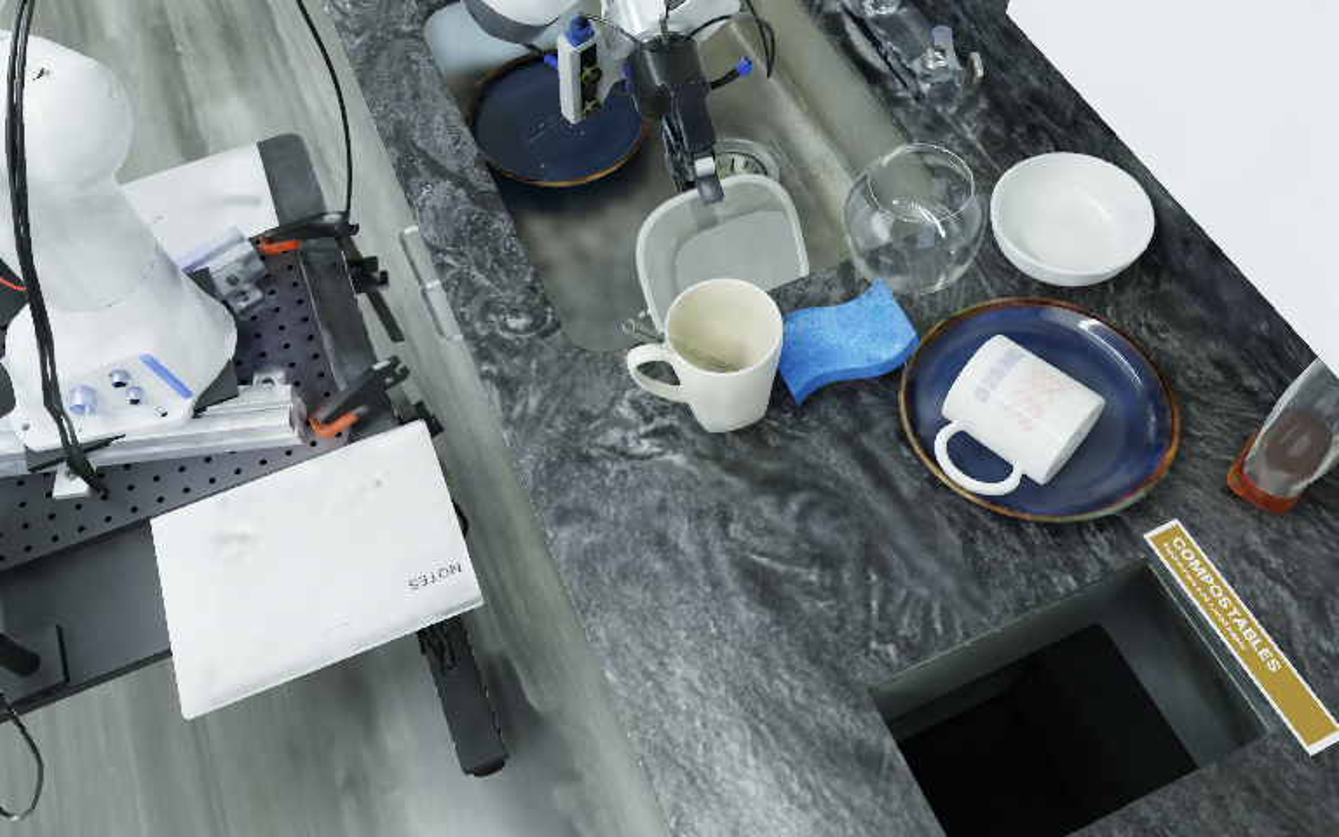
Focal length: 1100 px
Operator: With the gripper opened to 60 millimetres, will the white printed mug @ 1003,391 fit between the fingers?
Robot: nope
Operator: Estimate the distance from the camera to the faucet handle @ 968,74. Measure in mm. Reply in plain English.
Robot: Its depth is about 1006 millimetres.
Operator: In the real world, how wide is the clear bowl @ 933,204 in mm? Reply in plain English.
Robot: About 122 millimetres.
